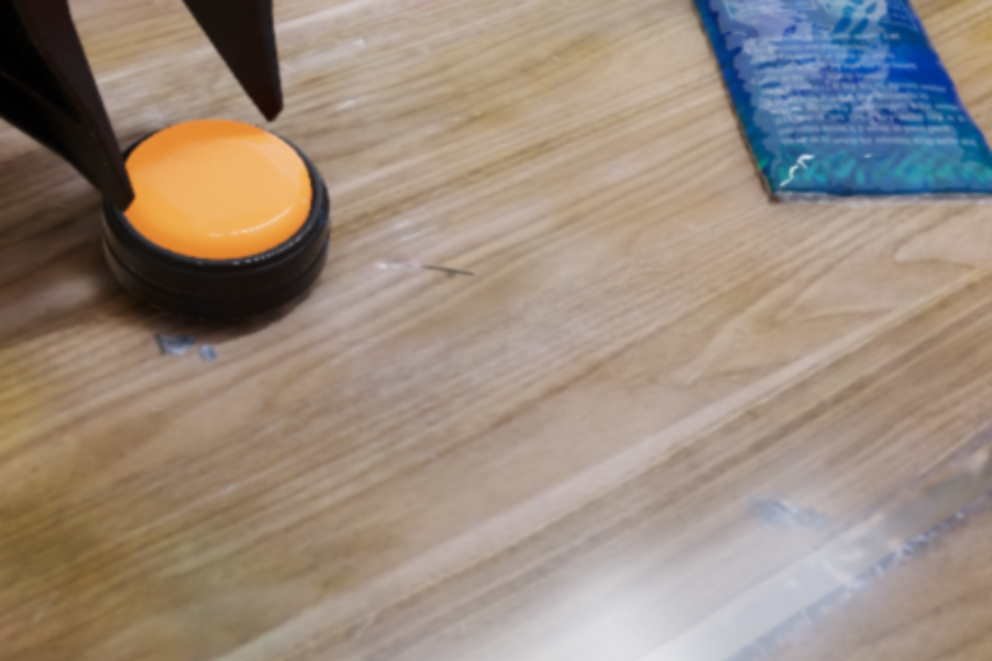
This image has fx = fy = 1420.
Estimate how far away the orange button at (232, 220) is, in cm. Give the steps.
Actual size ≈ 8.7 cm
Edges: (101, 220), (329, 220)
Size in pixels = 329 − 101 = 228 px
Distance from the camera = focal length × actual size / size in pixels = 1420 × 8.7 / 228 = 54.2 cm
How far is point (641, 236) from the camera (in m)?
0.612
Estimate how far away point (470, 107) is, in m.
0.649
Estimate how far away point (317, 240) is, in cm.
55.3
